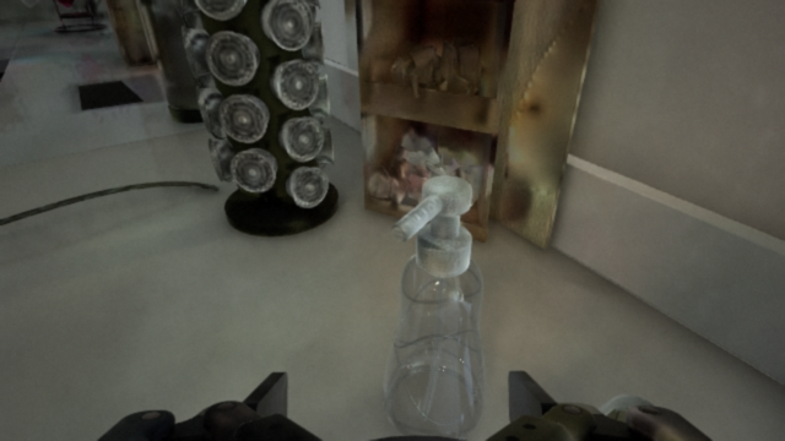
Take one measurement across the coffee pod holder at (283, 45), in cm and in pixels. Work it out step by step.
Actual size ~ 13.6 cm
Edge pixels: (203, 120), (329, 109)
Size in pixels = sqrt((329 - 203)**2 + (120 - 109)**2) = 126 px
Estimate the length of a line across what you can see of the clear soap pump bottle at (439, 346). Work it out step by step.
Actual size ~ 5.8 cm
Edge pixels: (391, 344), (481, 348)
Size in pixels = sqrt((481 - 391)**2 + (348 - 344)**2) = 90 px
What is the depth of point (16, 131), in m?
0.847
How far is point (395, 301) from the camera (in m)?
0.429
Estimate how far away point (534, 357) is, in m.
0.369
